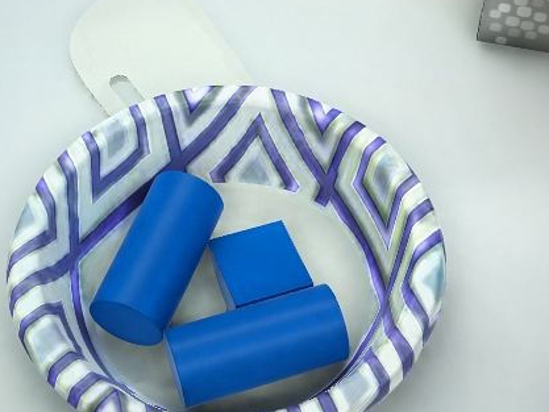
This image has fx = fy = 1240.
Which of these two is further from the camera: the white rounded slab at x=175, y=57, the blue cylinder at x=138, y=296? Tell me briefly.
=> My answer is the white rounded slab.
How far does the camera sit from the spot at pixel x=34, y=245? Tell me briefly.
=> Looks like 433 mm.
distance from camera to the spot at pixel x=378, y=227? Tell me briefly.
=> Its depth is about 458 mm.
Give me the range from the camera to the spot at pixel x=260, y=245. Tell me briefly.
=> Somewhere near 459 mm.
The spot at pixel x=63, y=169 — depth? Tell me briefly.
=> Roughly 452 mm from the viewpoint.
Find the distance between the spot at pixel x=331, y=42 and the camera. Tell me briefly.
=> The spot at pixel x=331, y=42 sits about 544 mm away.
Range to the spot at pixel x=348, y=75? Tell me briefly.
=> Somewhere near 533 mm.
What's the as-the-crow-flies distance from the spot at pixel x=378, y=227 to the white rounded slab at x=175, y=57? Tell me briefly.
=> Roughly 133 mm in a straight line.
